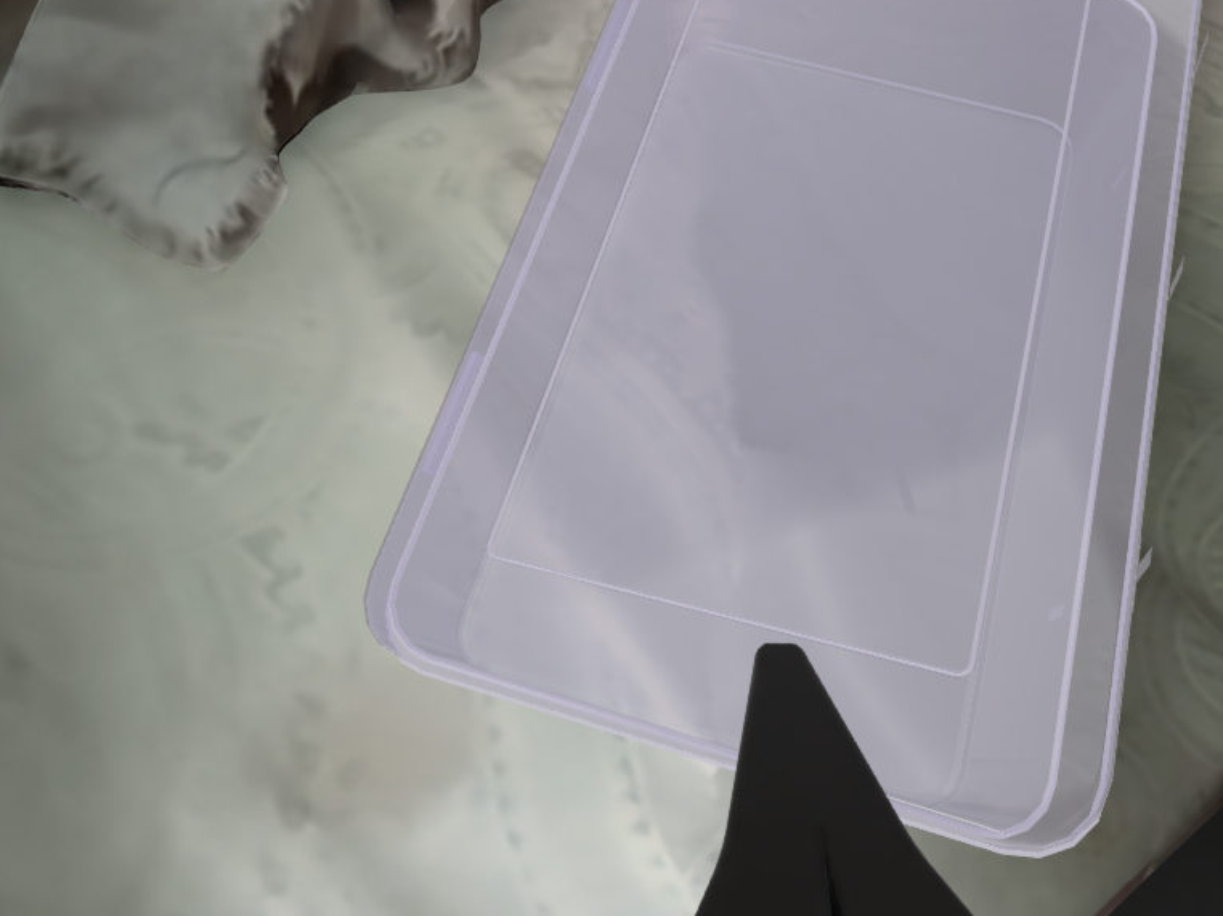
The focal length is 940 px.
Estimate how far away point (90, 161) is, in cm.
20.4
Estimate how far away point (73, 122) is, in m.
0.201
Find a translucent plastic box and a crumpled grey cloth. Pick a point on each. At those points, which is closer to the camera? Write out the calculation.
Translucent plastic box: at (727, 385), depth ~ 13.7 cm
Crumpled grey cloth: at (158, 7), depth ~ 19.4 cm
Comparison: 13.7 < 19.4
Answer: translucent plastic box
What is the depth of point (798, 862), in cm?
7.3
